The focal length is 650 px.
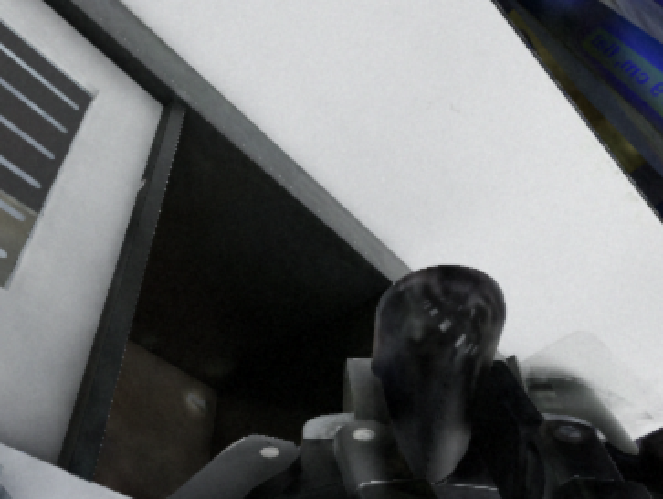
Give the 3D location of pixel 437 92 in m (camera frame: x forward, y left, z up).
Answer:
(0.642, -0.104, 0.153)

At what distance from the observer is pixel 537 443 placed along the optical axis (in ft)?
0.41

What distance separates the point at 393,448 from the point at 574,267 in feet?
2.44

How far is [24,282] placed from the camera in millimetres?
338

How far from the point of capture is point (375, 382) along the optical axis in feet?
0.50

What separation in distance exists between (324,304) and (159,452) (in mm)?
235

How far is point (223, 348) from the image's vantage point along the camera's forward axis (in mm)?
756

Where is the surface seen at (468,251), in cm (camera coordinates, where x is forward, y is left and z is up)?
(78.0, -16.5, -0.3)

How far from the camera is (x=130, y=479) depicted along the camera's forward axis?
0.64m

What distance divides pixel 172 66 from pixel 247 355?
0.34m

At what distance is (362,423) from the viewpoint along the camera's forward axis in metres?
0.13

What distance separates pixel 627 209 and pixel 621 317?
19.0cm

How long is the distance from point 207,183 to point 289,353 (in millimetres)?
242

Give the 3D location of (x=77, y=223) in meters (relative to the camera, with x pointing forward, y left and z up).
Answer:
(0.393, 0.152, 0.015)

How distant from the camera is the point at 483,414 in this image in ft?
0.53

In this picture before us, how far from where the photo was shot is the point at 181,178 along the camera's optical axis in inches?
23.61

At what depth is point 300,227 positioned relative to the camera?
643mm
